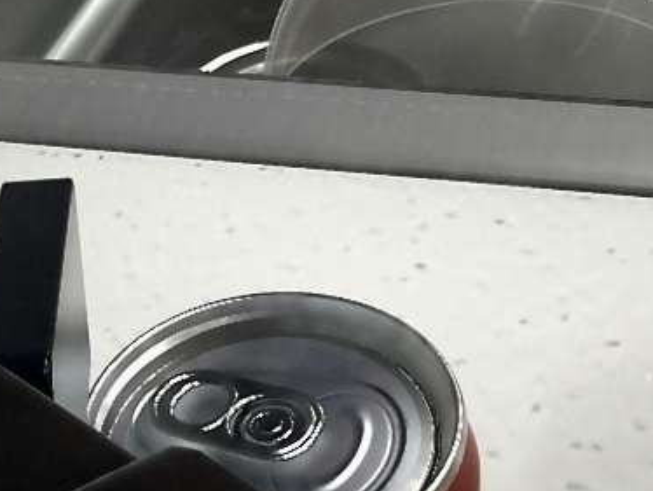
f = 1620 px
**Question:** quick check: the point at <329, 194> or the point at <501, 366> closer to cam?
**Answer:** It's the point at <501, 366>.

**Question:** If you measured straight from the point at <550, 476> to the point at <501, 366> with a ruler, what would you get in inches?
**Answer:** Best guess: 1.4 in.

**Question:** How much farther off is the point at <528, 350> than the point at <456, 462> in inches?
**Answer:** 6.8 in behind.

**Question:** Going by depth from the camera, is the point at <119, 130> the nearer one relative to the point at <550, 476>?
**Answer:** no

**Question:** How far off is the point at <384, 456> from whoever took this picture in inches?
**Answer:** That's 8.7 in.

**Question:** I want to know how far the point at <119, 130> is from the point at <528, 350>. (Unit: inches)
**Answer:** Roughly 5.7 in in a straight line.

**Question:** How far is the point at <456, 462> from the point at <329, 194> in inches?
**Answer:** 9.1 in or so.

